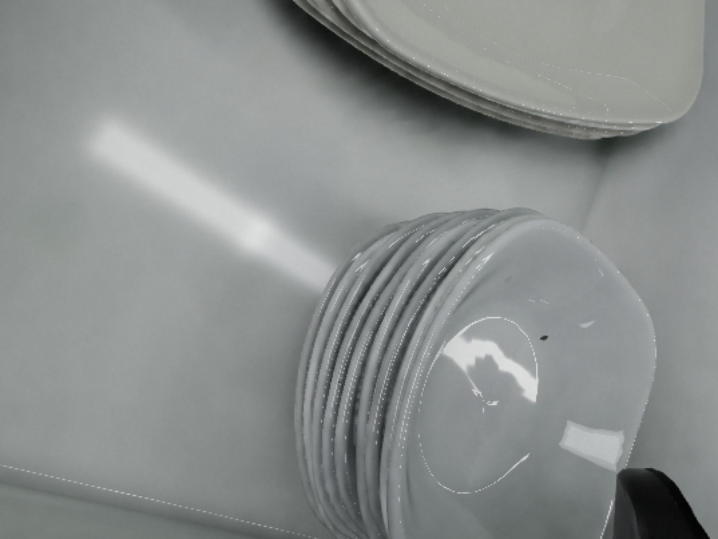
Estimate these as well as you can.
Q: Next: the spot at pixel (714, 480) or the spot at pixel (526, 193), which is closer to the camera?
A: The spot at pixel (714, 480).
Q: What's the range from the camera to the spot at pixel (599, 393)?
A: 24.8 cm.
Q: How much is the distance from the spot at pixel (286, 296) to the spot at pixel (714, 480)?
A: 19.2 cm.
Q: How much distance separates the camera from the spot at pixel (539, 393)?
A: 24.9 cm.
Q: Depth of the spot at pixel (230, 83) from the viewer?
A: 22.5 cm.
